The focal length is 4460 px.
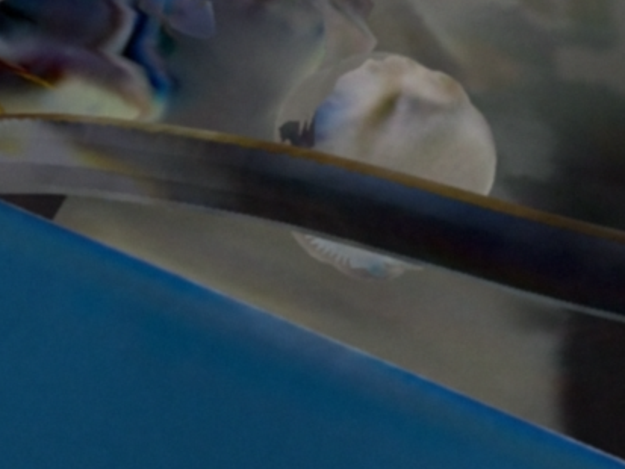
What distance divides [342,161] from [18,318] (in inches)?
3.01

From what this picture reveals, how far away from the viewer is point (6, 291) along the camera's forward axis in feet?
1.507

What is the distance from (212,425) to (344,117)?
111mm

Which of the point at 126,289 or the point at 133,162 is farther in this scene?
the point at 133,162

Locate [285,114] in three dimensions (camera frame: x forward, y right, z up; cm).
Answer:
(56.5, -0.3, 1.5)

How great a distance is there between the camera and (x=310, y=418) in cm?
44.9

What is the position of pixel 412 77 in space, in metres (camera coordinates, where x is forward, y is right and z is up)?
(0.562, 0.013, 0.020)

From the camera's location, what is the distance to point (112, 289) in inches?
17.96

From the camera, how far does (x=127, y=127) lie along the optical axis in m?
0.542

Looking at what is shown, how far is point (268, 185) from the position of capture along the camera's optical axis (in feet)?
1.729

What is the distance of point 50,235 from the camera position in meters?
0.458

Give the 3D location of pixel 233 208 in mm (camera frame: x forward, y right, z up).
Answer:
(532, -9, 3)

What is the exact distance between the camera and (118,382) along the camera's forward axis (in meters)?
0.455

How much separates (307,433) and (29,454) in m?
0.030

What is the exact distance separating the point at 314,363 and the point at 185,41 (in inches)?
5.66

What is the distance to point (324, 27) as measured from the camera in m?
0.594

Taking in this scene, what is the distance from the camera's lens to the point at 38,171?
0.548m

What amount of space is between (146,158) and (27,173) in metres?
0.019

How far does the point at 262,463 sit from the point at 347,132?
0.370 ft
